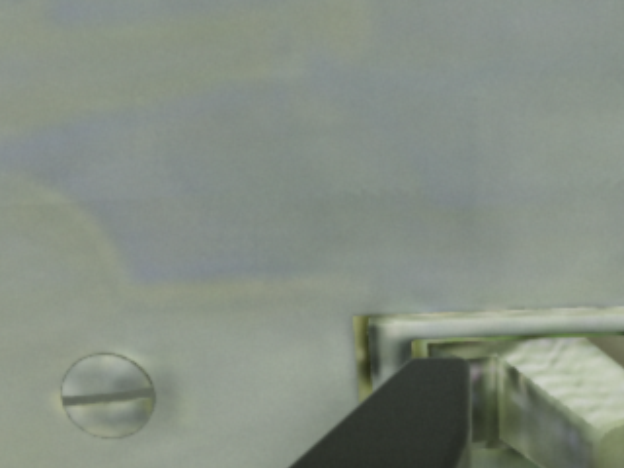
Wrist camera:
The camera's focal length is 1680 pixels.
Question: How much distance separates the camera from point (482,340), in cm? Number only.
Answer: 12.0

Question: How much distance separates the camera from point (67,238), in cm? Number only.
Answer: 12.0

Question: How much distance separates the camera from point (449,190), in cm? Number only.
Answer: 11.6

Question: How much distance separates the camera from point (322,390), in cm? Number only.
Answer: 12.4

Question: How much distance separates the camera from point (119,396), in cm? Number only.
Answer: 12.5

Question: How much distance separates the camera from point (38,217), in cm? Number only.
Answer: 11.9

